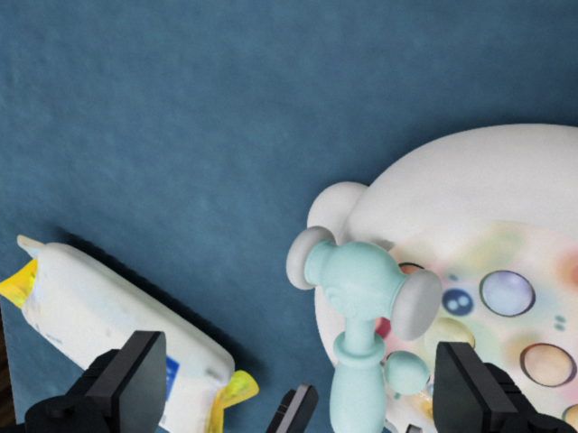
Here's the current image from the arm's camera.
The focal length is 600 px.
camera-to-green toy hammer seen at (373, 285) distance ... 0.268 metres
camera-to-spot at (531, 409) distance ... 0.120 metres
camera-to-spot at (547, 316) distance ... 0.268 metres
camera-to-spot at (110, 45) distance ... 0.392 metres
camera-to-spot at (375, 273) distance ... 0.269 metres
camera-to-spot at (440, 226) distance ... 0.275 metres
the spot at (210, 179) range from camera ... 0.399 metres
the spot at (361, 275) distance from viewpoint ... 0.269 metres
